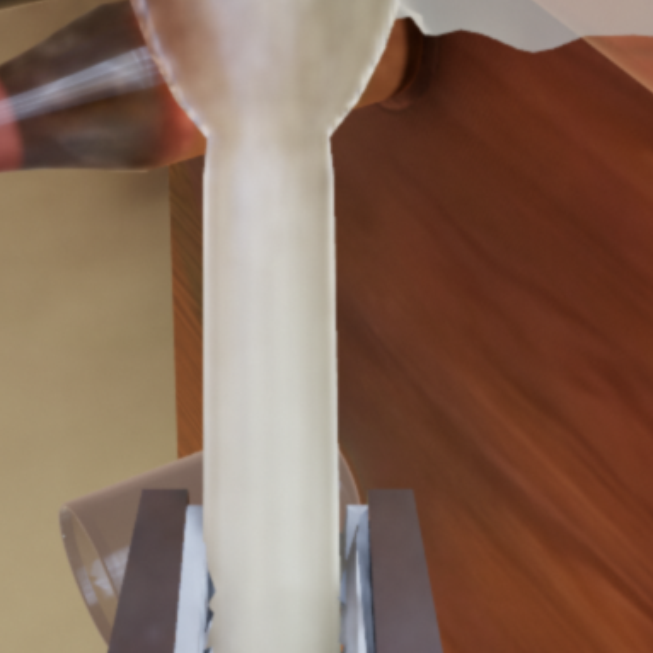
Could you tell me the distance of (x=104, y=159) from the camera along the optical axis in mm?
437

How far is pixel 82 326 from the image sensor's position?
93.9 centimetres

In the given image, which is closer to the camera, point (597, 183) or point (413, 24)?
point (597, 183)

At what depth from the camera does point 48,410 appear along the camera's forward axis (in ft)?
3.237

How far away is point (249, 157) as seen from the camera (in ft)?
0.353

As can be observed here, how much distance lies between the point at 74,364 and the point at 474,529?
477 millimetres

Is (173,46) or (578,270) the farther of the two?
(578,270)

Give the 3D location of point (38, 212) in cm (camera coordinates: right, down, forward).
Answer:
(-21.3, -8.4, 83.0)

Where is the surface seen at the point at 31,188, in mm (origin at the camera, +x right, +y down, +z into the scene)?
(-213, -100, 812)

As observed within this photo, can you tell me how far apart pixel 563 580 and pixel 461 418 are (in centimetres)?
9.1

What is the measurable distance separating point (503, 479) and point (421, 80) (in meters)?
0.196

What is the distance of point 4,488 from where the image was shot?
102.5 centimetres

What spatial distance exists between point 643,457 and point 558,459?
2.22 inches

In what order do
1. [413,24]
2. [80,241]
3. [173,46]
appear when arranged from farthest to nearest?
[80,241] → [413,24] → [173,46]

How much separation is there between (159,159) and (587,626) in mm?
293

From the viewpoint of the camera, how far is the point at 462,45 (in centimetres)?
46.8

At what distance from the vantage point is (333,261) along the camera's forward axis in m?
0.105

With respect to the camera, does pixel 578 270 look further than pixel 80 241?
No

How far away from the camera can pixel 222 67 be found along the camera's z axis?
10.9 cm

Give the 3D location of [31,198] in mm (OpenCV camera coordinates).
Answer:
(-215, -93, 818)

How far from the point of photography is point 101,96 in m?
0.420

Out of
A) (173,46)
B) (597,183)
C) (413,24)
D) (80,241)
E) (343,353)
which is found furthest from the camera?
(80,241)

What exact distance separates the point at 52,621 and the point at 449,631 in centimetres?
68.6
